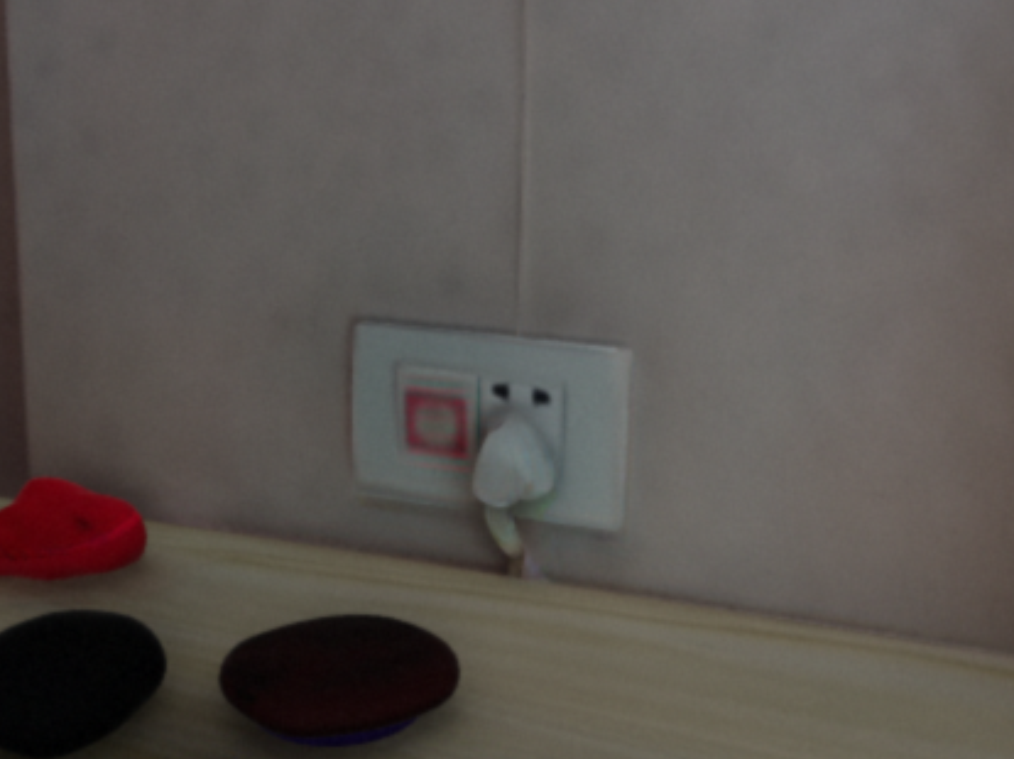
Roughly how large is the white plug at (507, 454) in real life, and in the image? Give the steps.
Real span: about 3.2 cm
Opposite edges: (499, 421), (519, 501)
Apparent span = sqrt((519 - 499)^2 + (501 - 421)^2) = 82 px
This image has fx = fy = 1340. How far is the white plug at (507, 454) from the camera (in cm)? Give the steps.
Distance from the camera = focal length * real span / apparent span = 1340 * 3.2 / 82 = 52.3 cm
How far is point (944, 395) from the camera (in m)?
0.49
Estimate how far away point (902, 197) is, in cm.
48.3
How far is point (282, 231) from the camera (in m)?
0.57
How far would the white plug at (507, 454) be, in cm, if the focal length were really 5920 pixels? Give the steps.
Distance from the camera = focal length * real span / apparent span = 5920 * 3.2 / 82 = 231.0 cm
